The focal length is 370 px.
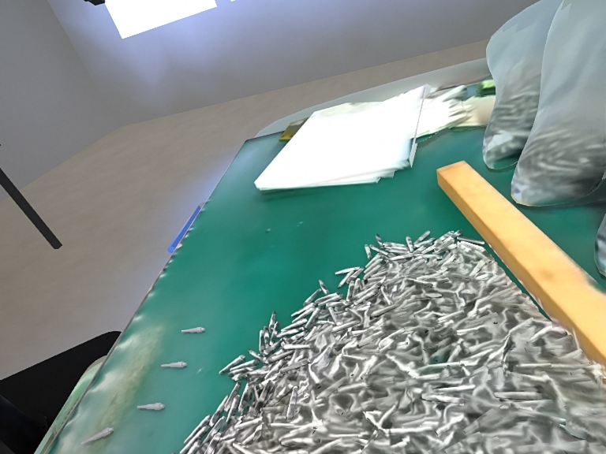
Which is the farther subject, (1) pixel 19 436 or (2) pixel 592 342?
(1) pixel 19 436

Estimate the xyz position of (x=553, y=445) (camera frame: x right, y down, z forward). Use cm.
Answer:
(13.6, 11.9, 19.9)

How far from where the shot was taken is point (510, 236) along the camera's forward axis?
330mm

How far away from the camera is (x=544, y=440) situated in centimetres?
20.3

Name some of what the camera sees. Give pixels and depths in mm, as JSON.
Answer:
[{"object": "wooden bar", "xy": [551, 273], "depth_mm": 286}]

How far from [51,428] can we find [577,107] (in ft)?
2.192

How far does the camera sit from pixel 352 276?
37.0cm

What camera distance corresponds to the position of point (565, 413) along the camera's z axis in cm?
21.5

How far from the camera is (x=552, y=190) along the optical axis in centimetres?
35.9

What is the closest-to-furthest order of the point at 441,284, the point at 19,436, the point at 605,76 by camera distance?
the point at 441,284 → the point at 605,76 → the point at 19,436

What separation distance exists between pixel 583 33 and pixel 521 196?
0.586ft

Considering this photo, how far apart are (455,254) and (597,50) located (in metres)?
0.245

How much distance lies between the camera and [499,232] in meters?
0.338

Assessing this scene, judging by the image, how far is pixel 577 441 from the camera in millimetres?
199

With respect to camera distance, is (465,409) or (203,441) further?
(203,441)

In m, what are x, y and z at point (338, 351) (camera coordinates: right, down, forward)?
(0.028, 0.099, 0.289)

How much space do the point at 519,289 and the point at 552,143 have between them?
16.6 centimetres

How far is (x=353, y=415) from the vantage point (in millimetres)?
255
